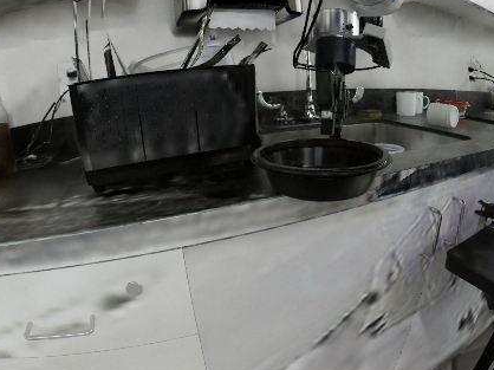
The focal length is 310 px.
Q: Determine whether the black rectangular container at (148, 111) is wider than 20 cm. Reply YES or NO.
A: NO
